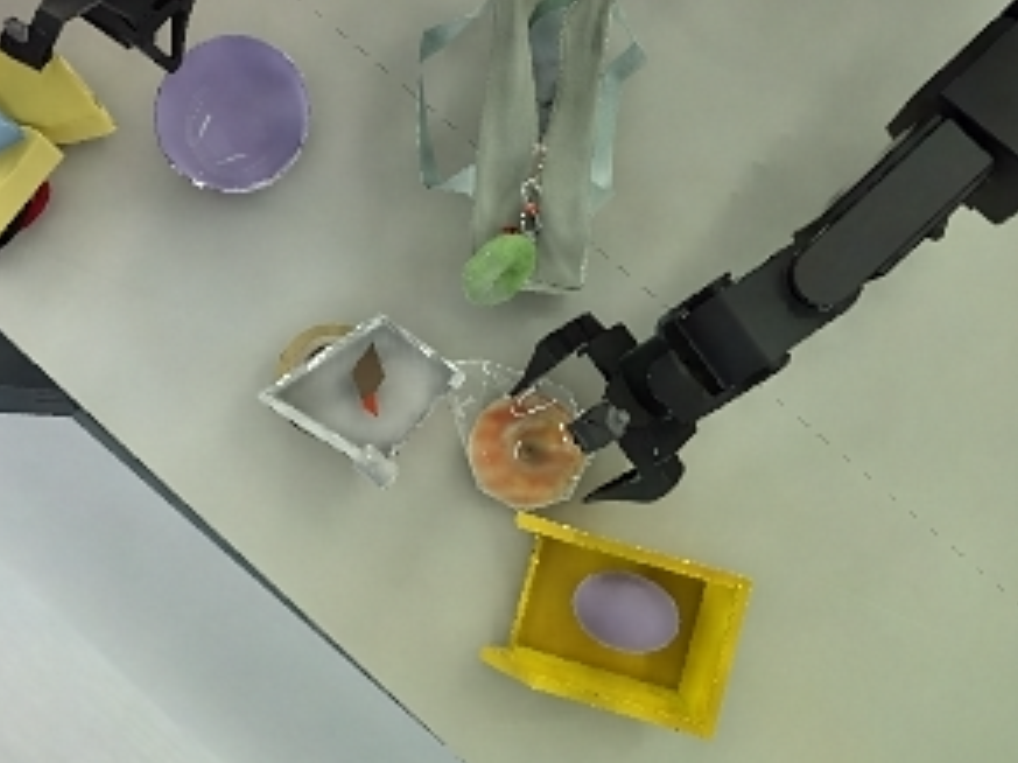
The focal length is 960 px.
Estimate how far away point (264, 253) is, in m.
0.84
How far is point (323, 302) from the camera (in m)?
0.84
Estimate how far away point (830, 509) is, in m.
0.79
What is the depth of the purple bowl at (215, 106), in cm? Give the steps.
Real size ≈ 13.2 cm
Edge pixels: (153, 113), (311, 113)
Size in pixels = 311 - 153 = 158 px
Distance from the camera = focal length × real size / size in pixels = 960 × 13.2 / 158 = 80.2 cm
